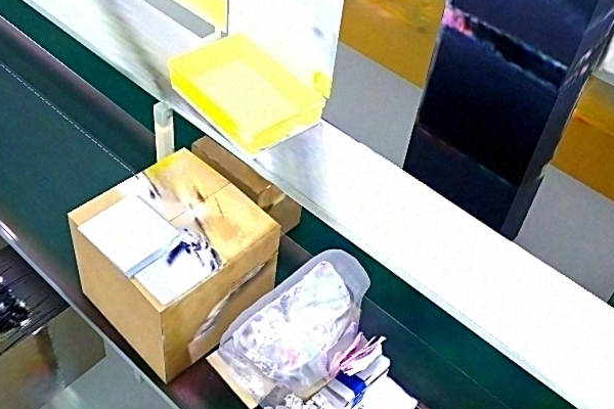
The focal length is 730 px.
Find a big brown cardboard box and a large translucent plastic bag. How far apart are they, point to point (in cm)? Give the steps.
Big brown cardboard box: pixel (193, 195), depth ≈ 205.2 cm
Large translucent plastic bag: pixel (277, 345), depth ≈ 189.3 cm
Offset across the image ≈ 44.8 cm
Depth offset = 205.2 − 189.3 = 15.9 cm
Straight-line distance = √(offset across the image² + depth offset²) = √(44.8² + 15.9²) = 47.5 cm
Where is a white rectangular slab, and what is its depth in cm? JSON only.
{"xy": [377, 406], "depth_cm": 202.2}
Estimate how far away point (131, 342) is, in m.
2.088
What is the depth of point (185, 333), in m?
1.949
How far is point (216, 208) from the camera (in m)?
2.029
